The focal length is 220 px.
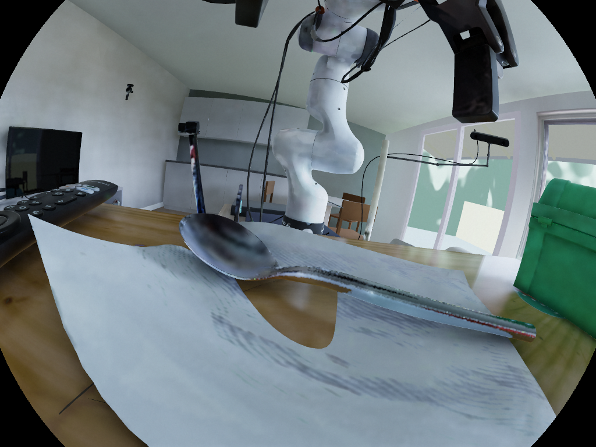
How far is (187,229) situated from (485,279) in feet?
0.686

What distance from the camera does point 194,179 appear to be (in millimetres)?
763

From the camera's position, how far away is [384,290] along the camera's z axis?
0.067 meters

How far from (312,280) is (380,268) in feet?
0.186

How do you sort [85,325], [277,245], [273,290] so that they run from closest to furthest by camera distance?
[85,325] → [273,290] → [277,245]

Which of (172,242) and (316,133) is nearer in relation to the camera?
(172,242)

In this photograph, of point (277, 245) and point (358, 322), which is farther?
point (277, 245)

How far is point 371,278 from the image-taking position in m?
0.104

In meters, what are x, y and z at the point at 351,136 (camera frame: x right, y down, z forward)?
(0.135, -0.221, 0.525)

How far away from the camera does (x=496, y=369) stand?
0.126 ft

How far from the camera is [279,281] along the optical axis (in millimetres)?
90

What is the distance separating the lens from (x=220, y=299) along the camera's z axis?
0.215 ft

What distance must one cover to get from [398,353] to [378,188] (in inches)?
33.45

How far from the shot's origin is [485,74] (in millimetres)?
53

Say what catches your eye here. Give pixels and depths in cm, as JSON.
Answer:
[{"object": "steel spoon", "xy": [247, 264], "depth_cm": 9.0}]

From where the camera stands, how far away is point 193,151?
74.2 centimetres

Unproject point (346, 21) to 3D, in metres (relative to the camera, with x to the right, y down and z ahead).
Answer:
(0.108, -0.455, 0.348)
